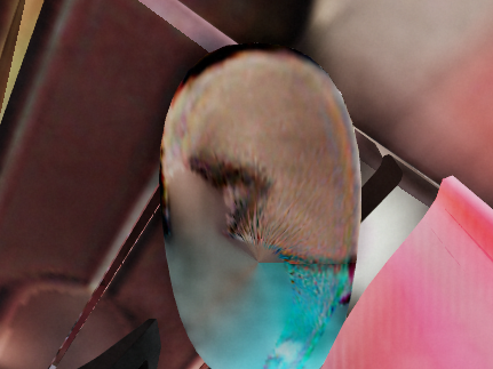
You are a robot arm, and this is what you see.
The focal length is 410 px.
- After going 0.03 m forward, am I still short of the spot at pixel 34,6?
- No
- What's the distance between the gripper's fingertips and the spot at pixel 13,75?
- About 11.7 cm
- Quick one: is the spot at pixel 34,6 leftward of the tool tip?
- Yes
